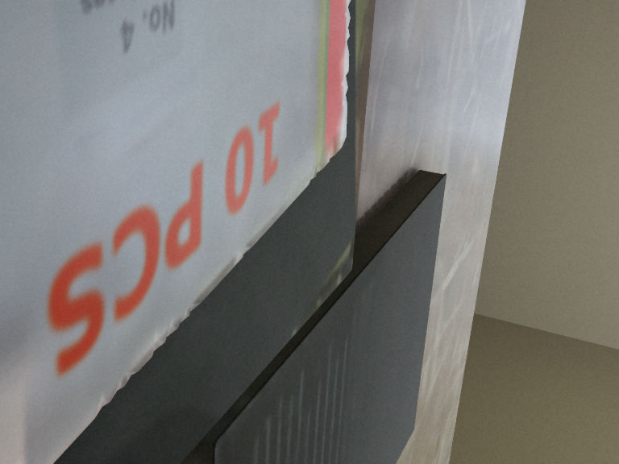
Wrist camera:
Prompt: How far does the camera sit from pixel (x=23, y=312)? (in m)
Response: Looks like 0.114 metres.

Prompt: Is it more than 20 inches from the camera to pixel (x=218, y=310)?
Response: no

